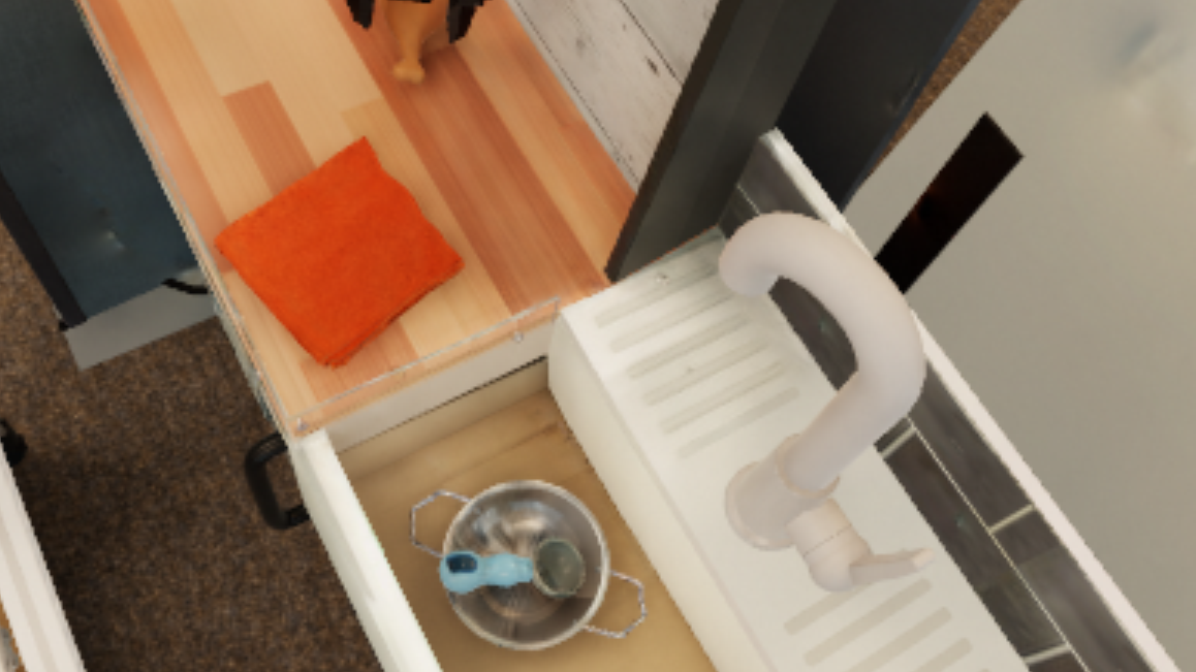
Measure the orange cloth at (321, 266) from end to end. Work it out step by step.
Physical size ≈ 10.8 cm
Edge pixels: (268, 309), (411, 194)
Size in pixels = √((411 - 268)² + (309 - 194)²) = 184 px
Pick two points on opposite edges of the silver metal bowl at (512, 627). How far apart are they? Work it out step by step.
Physical size ≈ 9.9 cm
Edge pixels: (516, 480), (537, 650)
Size in pixels = √((537 - 516)² + (650 - 480)²) = 171 px
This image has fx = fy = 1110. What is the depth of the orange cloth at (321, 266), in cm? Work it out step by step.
Depth = focal length · physical size / size in pixels = 1110 · 10.8 / 184 = 65.2 cm
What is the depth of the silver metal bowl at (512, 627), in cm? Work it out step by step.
Depth = focal length · physical size / size in pixels = 1110 · 9.9 / 171 = 64.3 cm
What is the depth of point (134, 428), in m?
1.11
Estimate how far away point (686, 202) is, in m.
0.63
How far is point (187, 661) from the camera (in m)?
1.02
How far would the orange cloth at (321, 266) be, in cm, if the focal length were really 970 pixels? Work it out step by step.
Depth = focal length · physical size / size in pixels = 970 · 10.8 / 184 = 56.9 cm
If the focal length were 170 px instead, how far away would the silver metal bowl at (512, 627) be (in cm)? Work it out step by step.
Depth = focal length · physical size / size in pixels = 170 · 9.9 / 171 = 9.8 cm
